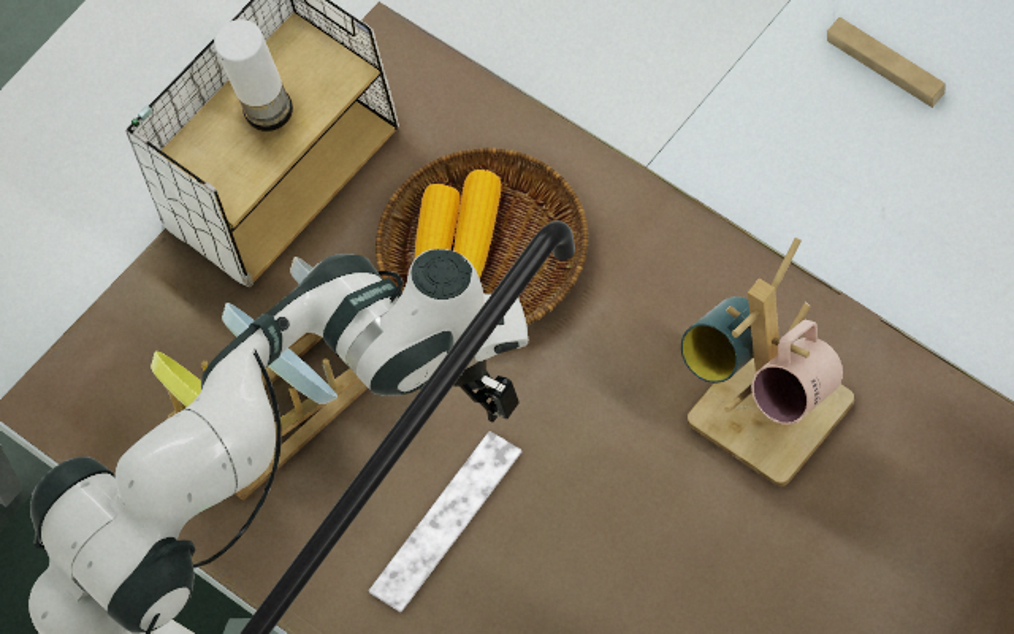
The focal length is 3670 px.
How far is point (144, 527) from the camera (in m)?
4.057
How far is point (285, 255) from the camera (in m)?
4.890
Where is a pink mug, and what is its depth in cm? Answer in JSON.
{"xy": [786, 390], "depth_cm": 458.0}
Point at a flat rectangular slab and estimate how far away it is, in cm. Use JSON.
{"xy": [441, 528], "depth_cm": 467.8}
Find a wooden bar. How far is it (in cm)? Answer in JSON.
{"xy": [926, 83], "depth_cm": 488.8}
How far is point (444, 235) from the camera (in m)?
4.822
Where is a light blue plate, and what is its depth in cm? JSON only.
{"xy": [303, 376], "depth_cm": 459.0}
